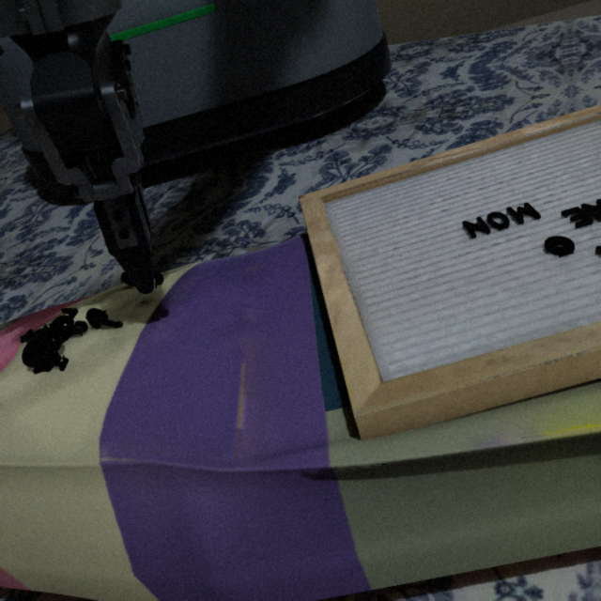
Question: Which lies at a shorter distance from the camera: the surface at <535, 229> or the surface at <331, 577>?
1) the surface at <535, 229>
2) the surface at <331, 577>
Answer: 2) the surface at <331, 577>

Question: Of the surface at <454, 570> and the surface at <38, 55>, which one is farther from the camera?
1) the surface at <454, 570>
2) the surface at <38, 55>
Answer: 1) the surface at <454, 570>

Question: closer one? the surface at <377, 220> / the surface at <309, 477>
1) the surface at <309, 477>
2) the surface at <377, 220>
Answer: 1) the surface at <309, 477>

